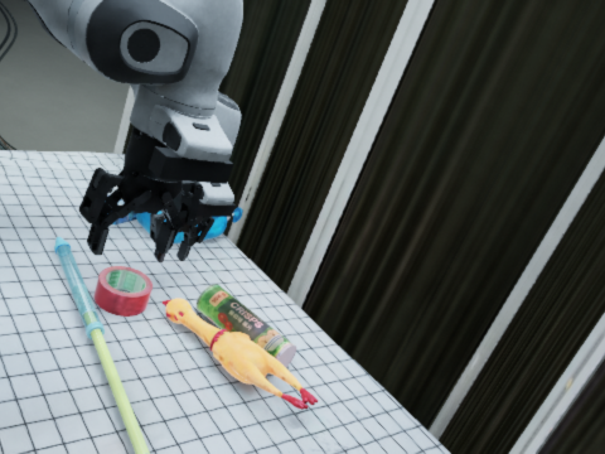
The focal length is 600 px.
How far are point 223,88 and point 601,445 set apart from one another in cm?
145.0

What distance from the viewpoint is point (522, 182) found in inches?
56.28

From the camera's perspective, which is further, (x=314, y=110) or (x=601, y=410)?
(x=314, y=110)

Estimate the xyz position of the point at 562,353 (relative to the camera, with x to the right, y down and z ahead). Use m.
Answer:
(0.473, 0.231, 1.109)

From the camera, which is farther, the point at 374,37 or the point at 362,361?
the point at 362,361

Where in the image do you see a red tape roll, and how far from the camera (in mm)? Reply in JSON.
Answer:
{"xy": [141, 296], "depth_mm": 1097}

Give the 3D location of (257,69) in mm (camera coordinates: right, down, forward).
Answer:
(-139, -488, 1861)

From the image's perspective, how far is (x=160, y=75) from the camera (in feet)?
1.917

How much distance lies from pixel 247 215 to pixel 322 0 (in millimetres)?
708

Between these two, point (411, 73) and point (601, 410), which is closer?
point (601, 410)

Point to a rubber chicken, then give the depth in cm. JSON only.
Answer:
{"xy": [245, 366], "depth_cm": 101.2}

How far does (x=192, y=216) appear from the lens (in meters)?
0.766

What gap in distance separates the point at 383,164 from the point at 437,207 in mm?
171

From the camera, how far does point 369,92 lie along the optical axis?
1428mm

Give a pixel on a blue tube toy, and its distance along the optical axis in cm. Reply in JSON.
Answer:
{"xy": [127, 415], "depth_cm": 86.8}

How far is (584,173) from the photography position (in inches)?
55.20

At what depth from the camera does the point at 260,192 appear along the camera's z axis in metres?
1.930

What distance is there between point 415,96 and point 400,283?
47.8 centimetres

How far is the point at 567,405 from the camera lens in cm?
101.1

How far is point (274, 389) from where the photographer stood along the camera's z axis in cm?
99.8
